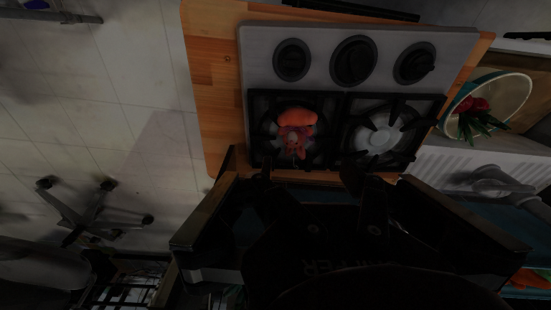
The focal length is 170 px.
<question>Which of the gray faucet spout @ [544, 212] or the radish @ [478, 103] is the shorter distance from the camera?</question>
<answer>gray faucet spout</answer>
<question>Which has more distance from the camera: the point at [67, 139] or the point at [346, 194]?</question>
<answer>point at [67, 139]</answer>
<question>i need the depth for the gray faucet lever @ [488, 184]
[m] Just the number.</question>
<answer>0.287</answer>
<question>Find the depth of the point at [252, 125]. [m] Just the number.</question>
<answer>0.262</answer>
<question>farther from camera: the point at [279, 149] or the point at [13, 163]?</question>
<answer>point at [13, 163]</answer>
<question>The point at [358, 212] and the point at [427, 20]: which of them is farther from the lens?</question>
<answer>point at [427, 20]</answer>
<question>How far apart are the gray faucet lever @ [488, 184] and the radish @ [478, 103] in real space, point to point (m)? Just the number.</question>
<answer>0.150</answer>
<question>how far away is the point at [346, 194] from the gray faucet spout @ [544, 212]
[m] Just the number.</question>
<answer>0.285</answer>
